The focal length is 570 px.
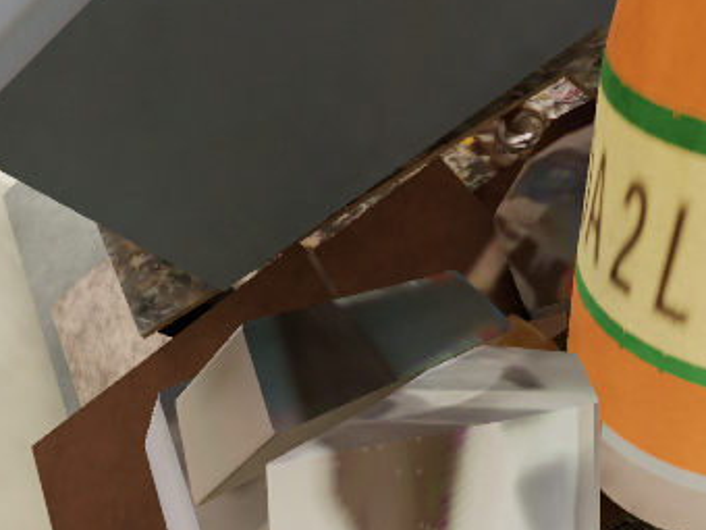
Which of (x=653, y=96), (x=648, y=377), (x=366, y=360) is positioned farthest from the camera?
(x=648, y=377)

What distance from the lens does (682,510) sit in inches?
10.66

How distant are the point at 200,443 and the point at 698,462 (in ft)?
0.68

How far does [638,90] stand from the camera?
0.17 meters

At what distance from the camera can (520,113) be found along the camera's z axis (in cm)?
91.6

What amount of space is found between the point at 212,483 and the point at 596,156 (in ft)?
0.54

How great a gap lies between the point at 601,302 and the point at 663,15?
0.344 ft

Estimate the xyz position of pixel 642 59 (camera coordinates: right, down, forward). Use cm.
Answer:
(7.4, -5.4, 17.0)

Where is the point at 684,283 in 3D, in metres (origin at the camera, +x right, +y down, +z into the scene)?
(0.097, 0.007, 0.192)

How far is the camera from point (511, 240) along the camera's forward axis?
0.31m

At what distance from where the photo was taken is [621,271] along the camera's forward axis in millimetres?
211

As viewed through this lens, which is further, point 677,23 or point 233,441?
point 677,23

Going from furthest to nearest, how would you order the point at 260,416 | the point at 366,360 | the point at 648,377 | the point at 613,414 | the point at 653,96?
the point at 613,414, the point at 648,377, the point at 653,96, the point at 366,360, the point at 260,416

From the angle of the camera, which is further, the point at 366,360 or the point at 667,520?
the point at 667,520

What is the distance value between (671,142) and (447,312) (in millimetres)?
80

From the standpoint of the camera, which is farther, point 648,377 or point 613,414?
point 613,414

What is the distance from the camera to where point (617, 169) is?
19.4cm

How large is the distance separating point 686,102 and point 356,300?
0.10 m

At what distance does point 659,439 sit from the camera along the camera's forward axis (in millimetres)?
244

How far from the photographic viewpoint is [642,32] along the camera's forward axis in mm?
168

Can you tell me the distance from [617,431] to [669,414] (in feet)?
0.11

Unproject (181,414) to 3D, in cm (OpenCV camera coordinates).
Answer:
(-4.1, 3.6, 12.8)

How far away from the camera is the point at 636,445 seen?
25.7 cm
